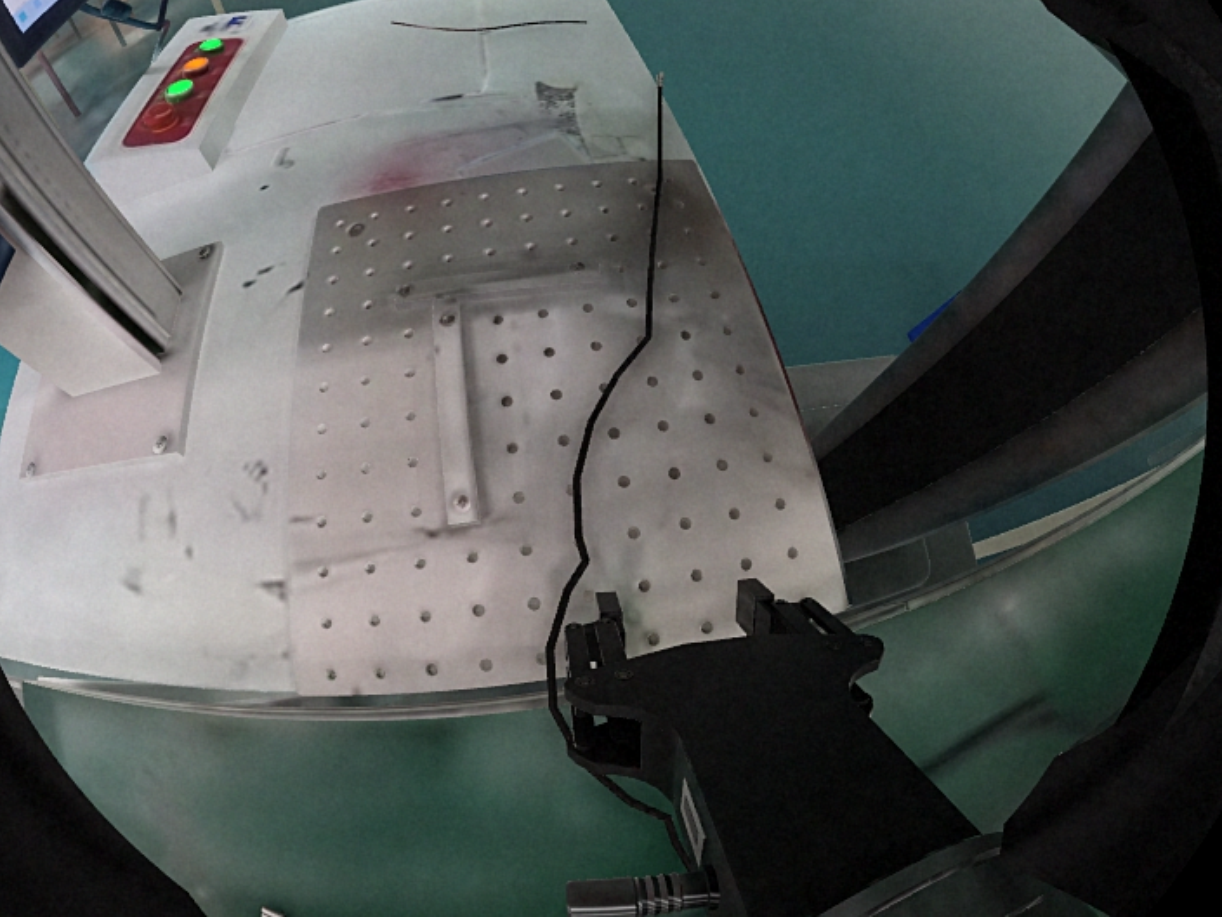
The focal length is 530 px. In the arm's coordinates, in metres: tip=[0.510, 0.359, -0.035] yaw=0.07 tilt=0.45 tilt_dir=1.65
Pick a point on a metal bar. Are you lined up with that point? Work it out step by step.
Metal bar: pixel (452, 464)
Going straight down, the gripper lands at: (661, 613)
Gap right in the image ≈ -0.093 m
Gap up in the image ≈ 0.074 m
Image right, in the arm's axes = (cos(yaw), sin(yaw)) = (cos(0.07), sin(0.07)) = (0.998, 0.070)
Image up, in the arm's axes = (-sin(yaw), cos(yaw)) = (-0.070, 0.998)
Move = gap right × image right + gap up × image up = -0.093 × (0.998, 0.070) + 0.074 × (-0.070, 0.998) = (-0.098, 0.067) m
Goal = tip + move = (0.510, 0.359) + (-0.098, 0.067) = (0.412, 0.426) m
Distance to move = √((-0.098)² + 0.067²) = 0.119 m
Lined up (within 0.02 m)? 0.119 ≥ 0.02, so no
